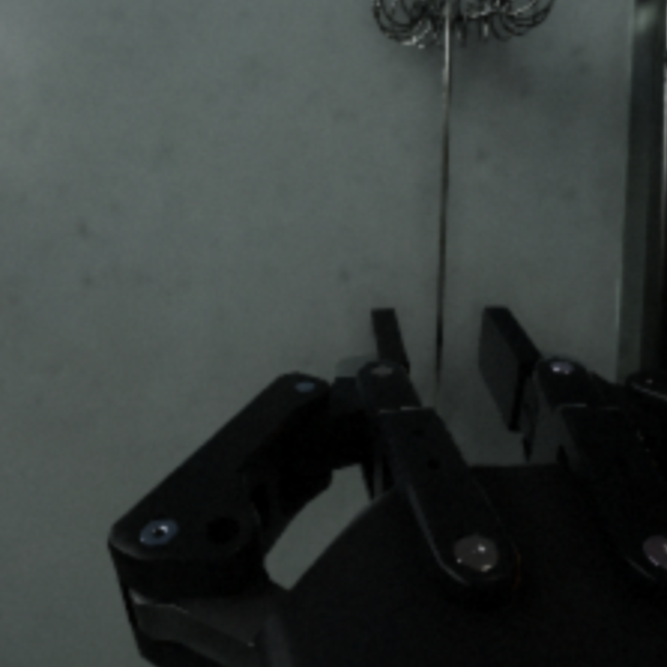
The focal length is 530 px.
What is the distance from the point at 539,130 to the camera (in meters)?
0.180

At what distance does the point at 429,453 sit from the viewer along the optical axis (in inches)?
3.60

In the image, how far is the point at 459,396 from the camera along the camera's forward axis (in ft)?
0.624

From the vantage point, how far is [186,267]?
0.185m

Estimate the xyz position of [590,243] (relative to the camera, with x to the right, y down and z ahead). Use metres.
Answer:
(0.087, -0.031, 0.184)

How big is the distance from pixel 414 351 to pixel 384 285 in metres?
0.025

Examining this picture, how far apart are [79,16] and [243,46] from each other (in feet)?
0.182

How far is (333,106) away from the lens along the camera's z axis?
0.589 ft

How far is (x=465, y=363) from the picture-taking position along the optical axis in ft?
0.619

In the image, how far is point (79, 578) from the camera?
0.650ft

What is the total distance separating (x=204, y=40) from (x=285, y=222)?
6.5cm

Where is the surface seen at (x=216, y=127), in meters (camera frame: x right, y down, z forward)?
(-0.040, -0.070, 0.180)

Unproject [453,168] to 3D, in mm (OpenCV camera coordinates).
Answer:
(40, -55, 182)

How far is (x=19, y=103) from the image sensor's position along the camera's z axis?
0.179m

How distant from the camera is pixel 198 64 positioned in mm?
178

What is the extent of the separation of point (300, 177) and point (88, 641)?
19.1cm
